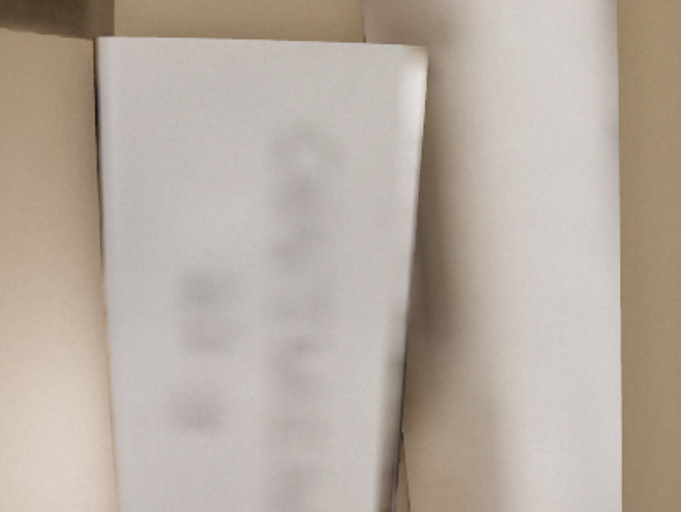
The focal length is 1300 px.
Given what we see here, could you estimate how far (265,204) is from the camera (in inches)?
5.32

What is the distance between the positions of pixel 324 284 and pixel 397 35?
32mm

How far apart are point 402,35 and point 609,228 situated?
3.2cm

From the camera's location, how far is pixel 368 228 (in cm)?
13.7

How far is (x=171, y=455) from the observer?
0.129m

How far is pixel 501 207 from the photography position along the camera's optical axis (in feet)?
0.469

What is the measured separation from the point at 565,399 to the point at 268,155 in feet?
0.132

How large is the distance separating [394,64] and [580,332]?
0.116ft

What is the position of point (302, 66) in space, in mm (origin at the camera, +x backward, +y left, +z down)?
(-142, 4, -21)

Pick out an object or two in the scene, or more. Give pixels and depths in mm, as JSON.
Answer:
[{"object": "white tube", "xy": [276, 150], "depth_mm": 137}]

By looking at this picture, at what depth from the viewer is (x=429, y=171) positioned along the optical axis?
0.143 meters

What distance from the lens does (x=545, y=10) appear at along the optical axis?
15.0cm

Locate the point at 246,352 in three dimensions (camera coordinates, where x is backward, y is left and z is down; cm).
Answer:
(-13.3, 1.0, 1.0)

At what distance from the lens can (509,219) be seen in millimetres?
143

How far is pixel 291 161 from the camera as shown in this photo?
13.7cm
